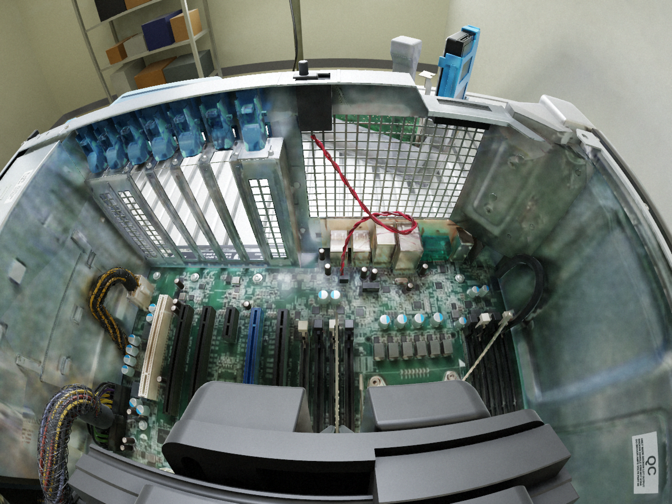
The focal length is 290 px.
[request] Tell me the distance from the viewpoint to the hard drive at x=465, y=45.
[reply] 253 mm.
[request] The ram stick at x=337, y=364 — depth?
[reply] 143 mm.
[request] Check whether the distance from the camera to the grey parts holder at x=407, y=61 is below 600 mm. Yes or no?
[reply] Yes.
